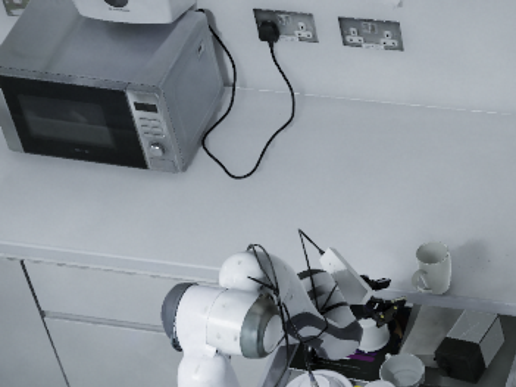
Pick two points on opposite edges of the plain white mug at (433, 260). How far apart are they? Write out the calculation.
Physical size ≈ 10.9 cm
Endpoints: (429, 292), (436, 241)
Apparent size = √((436 − 429)² + (292 − 241)²) = 51 px
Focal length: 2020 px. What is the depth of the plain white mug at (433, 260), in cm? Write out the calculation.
Depth = focal length × physical size ÷ apparent size = 2020 × 10.9 ÷ 51 = 431.7 cm
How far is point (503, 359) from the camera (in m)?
4.398
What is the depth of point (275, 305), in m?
3.533
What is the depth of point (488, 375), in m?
4.372
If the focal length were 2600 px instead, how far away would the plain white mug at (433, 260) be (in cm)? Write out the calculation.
Depth = focal length × physical size ÷ apparent size = 2600 × 10.9 ÷ 51 = 555.7 cm
